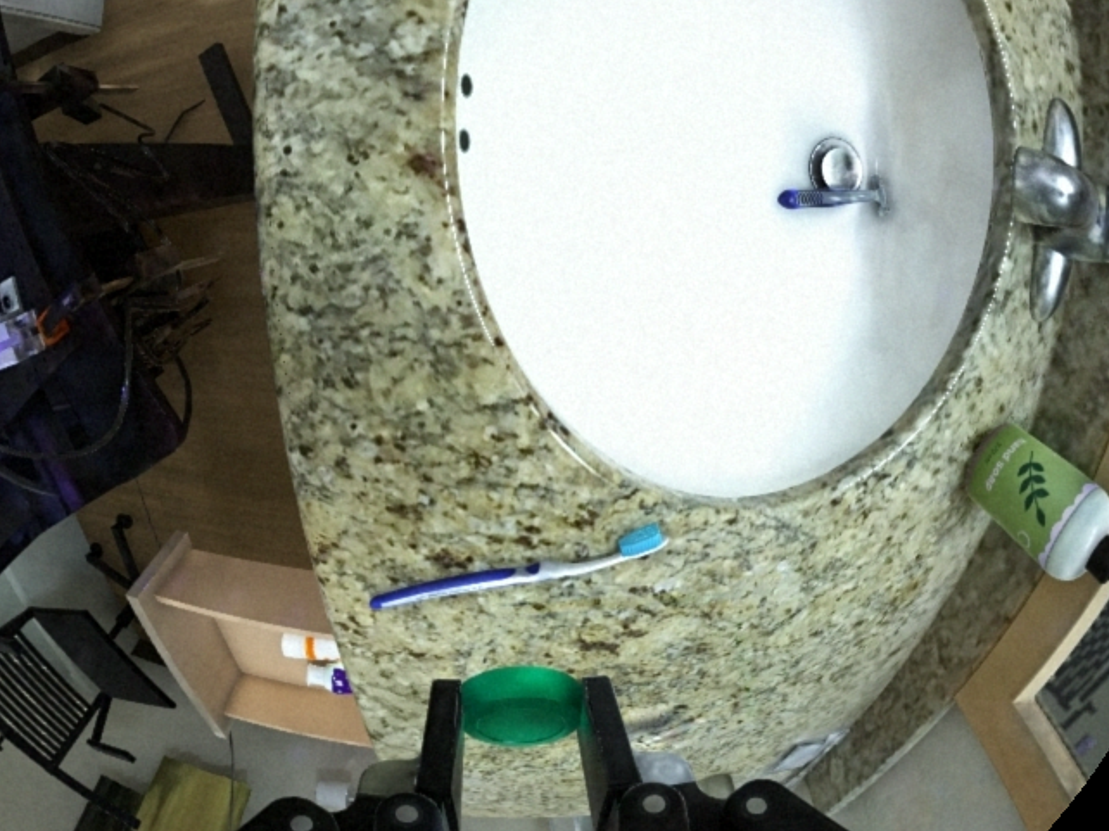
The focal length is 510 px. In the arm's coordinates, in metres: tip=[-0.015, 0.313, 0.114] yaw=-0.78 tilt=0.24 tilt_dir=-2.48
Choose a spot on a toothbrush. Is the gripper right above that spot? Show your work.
Toothbrush: pixel (539, 570)
Going straight down, the gripper lands at: (517, 428)
Offset right in the picture ≈ 0.015 m
Offset up in the picture ≈ -0.088 m
Picture right, in the arm's axes = (cos(yaw), sin(yaw)) = (cos(-0.78), sin(-0.78)) = (0.711, -0.703)
Picture up, in the arm's axes = (-sin(yaw), cos(yaw)) = (0.703, 0.711)
Move = offset right * picture right + offset up * picture up = 0.015 * (0.711, -0.703) + (-0.088) * (0.703, 0.711) = (-0.051, -0.073) m
New position = tip + move = (-0.015, 0.313) + (-0.051, -0.073) = (-0.066, 0.240) m
Distance to move = sqrt((-0.051)^2 + (-0.073)^2) = 0.089 m
Lined up (within 0.02 m)? 0.089 >= 0.02, so no
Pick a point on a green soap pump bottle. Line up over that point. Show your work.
Green soap pump bottle: pixel (1016, 486)
Going straight down, the gripper lands at: (517, 428)
Offset right in the picture ≈ 0.340 m
Offset up in the picture ≈ -0.034 m
Picture right, in the arm's axes = (cos(yaw), sin(yaw)) = (cos(-0.78), sin(-0.78)) = (0.711, -0.703)
Picture up, in the arm's axes = (-sin(yaw), cos(yaw)) = (0.703, 0.711)
Move = offset right * picture right + offset up * picture up = 0.340 * (0.711, -0.703) + (-0.034) * (0.703, 0.711) = (0.218, -0.263) m
New position = tip + move = (-0.015, 0.313) + (0.218, -0.263) = (0.203, 0.050) m
Distance to move = sqrt(0.218^2 + (-0.263)^2) = 0.342 m
Lined up before the move (within 0.02 m)? 0.342 >= 0.02, so no
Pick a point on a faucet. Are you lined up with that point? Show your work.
Faucet: pixel (1040, 182)
Going straight down, the gripper lands at: (517, 428)
Offset right in the picture ≈ 0.241 m
Offset up in the picture ≈ 0.150 m
Picture right, in the arm's axes = (cos(yaw), sin(yaw)) = (cos(-0.78), sin(-0.78)) = (0.711, -0.703)
Picture up, in the arm's axes = (-sin(yaw), cos(yaw)) = (0.703, 0.711)
Move = offset right * picture right + offset up * picture up = 0.241 * (0.711, -0.703) + 0.150 * (0.703, 0.711) = (0.277, -0.063) m
New position = tip + move = (-0.015, 0.313) + (0.277, -0.063) = (0.262, 0.250) m
Distance to move = sqrt(0.277^2 + (-0.063)^2) = 0.284 m
Lined up (within 0.02 m)? 0.284 >= 0.02, so no
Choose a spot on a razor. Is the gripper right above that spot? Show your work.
Razor: pixel (798, 196)
Going straight down, the gripper lands at: (517, 428)
Offset right in the picture ≈ 0.218 m
Offset up in the picture ≈ 0.121 m
Picture right, in the arm's axes = (cos(yaw), sin(yaw)) = (cos(-0.78), sin(-0.78)) = (0.711, -0.703)
Picture up, in the arm's axes = (-sin(yaw), cos(yaw)) = (0.703, 0.711)
Move = offset right * picture right + offset up * picture up = 0.218 * (0.711, -0.703) + 0.121 * (0.703, 0.711) = (0.240, -0.067) m
New position = tip + move = (-0.015, 0.313) + (0.240, -0.067) = (0.225, 0.246) m
Distance to move = sqrt(0.240^2 + (-0.067)^2) = 0.249 m
Lined up (within 0.02 m)? 0.249 >= 0.02, so no
